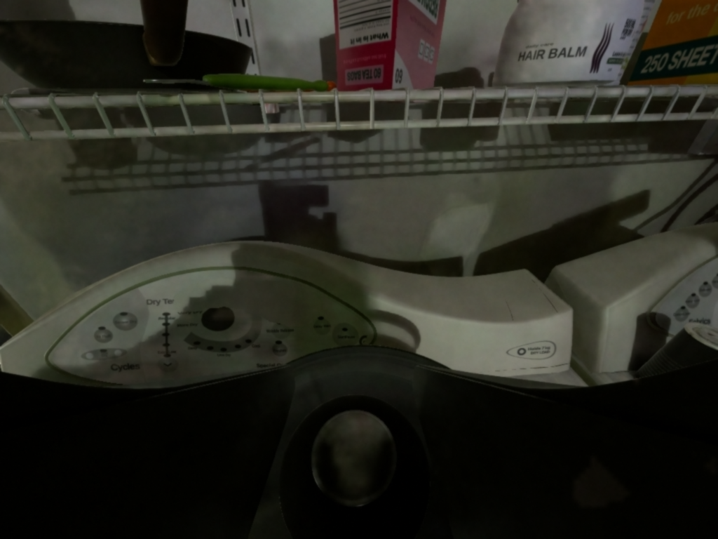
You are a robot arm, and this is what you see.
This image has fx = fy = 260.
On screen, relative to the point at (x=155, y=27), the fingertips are lower.
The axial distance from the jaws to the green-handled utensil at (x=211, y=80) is 13.6 cm.
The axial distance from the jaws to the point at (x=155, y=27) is 12.4 cm.
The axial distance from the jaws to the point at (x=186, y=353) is 15.0 cm.
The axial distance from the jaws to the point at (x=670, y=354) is 14.8 cm.
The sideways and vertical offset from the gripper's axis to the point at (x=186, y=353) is 19.2 cm left and 13.0 cm down.
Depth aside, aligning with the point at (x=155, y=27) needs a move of 11.7 cm left and 14.4 cm up.
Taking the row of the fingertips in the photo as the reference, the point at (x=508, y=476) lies below it.
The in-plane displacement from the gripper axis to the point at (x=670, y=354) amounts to 35.1 cm right and 12.9 cm down.
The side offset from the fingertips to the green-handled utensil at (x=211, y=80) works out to 9.6 cm left.
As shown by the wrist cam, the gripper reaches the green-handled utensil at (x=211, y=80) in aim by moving up.
